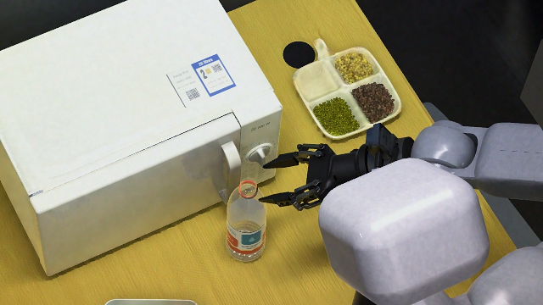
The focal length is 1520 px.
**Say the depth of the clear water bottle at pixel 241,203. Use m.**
About 2.44 m

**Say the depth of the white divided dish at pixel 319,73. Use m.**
About 2.79 m

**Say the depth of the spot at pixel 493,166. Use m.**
About 2.18 m

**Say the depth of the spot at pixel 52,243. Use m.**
About 2.45 m

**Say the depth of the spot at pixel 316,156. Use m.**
About 2.37 m

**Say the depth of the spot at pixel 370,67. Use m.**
About 2.79 m

